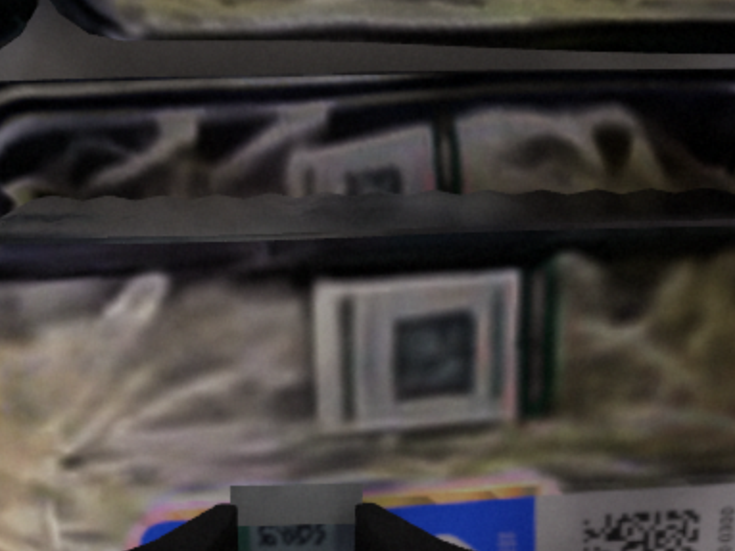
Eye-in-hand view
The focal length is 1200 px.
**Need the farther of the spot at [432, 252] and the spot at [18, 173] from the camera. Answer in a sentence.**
That's the spot at [18, 173].

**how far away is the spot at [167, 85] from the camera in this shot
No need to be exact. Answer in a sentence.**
I'd say 24 cm.

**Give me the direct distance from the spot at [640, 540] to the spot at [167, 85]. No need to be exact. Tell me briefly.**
About 13 cm apart.

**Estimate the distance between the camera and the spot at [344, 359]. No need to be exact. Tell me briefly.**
Looks like 17 cm.

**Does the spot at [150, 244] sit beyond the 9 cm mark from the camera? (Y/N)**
Y

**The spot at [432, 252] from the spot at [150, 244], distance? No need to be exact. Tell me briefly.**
About 4 cm, straight-line.

